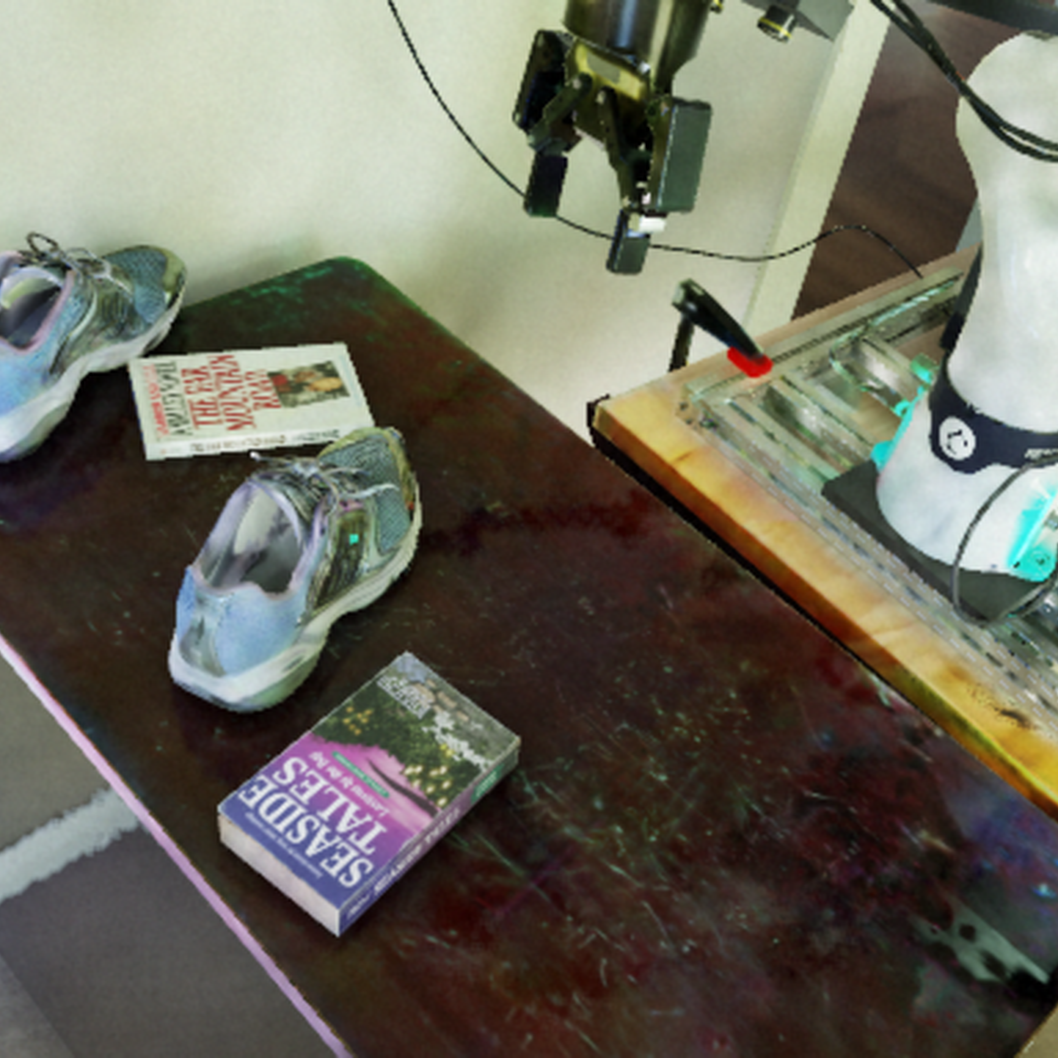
the book at (403, 770) est. width	108 mm
the book at (403, 770) distance to camera	870 mm
physical length of the book at (403, 770)	172 mm
